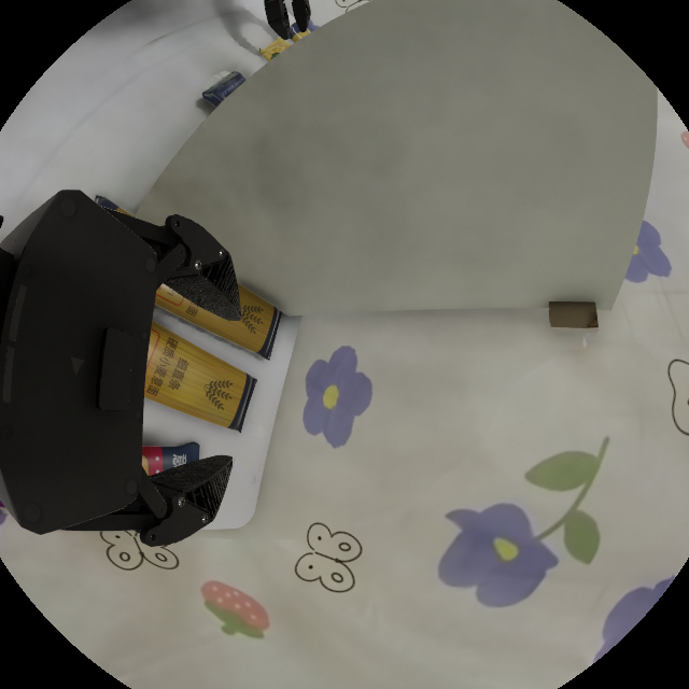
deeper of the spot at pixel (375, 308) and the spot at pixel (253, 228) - the spot at pixel (375, 308)
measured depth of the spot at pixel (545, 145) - 8.3 cm
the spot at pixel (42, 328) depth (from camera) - 3.4 cm
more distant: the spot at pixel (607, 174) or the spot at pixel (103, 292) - the spot at pixel (607, 174)
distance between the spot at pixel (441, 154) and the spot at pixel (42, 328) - 16.6 cm
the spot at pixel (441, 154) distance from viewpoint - 11.2 cm
